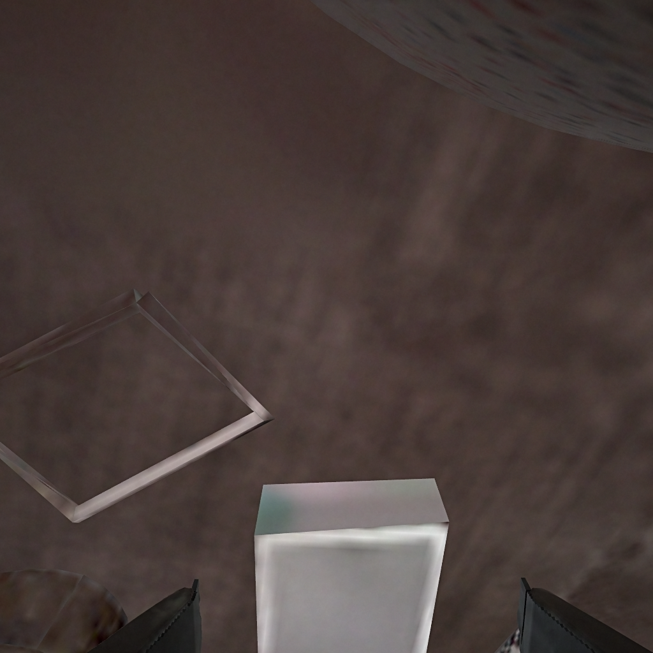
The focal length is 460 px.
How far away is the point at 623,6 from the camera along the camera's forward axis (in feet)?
0.055

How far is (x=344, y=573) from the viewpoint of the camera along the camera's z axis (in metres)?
0.087

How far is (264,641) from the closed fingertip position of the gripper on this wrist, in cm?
2.0

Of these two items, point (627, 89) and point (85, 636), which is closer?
point (627, 89)

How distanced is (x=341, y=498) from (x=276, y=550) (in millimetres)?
15

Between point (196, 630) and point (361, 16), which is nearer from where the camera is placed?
point (361, 16)

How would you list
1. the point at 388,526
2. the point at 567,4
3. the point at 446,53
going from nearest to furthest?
1. the point at 567,4
2. the point at 446,53
3. the point at 388,526

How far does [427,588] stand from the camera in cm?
8.9

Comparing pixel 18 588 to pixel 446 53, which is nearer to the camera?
pixel 446 53

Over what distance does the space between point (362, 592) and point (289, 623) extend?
1.6 centimetres

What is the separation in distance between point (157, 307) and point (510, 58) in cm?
6.3

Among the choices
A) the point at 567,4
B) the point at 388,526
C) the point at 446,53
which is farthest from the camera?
the point at 388,526

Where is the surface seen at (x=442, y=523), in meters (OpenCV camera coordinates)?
(0.021, 0.036, 0.084)

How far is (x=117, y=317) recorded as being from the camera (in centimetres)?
7.7

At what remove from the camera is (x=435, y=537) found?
85 millimetres

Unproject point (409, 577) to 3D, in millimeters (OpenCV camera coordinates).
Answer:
(16, 48, 88)

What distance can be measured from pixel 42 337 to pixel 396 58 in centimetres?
7.1

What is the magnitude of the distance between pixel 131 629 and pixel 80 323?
0.048m

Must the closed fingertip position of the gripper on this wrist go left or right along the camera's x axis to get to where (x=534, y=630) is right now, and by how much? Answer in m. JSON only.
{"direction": "right", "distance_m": 0.030}

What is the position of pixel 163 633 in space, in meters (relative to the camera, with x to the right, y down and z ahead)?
(-0.024, 0.046, 0.069)

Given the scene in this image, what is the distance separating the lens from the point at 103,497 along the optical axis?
9.1cm

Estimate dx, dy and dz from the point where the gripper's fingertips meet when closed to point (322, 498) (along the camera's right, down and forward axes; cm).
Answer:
(-0.7, -2.2, 0.2)

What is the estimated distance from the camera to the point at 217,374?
0.081 m

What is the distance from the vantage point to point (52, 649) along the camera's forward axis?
0.093 m

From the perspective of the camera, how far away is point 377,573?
0.087 meters
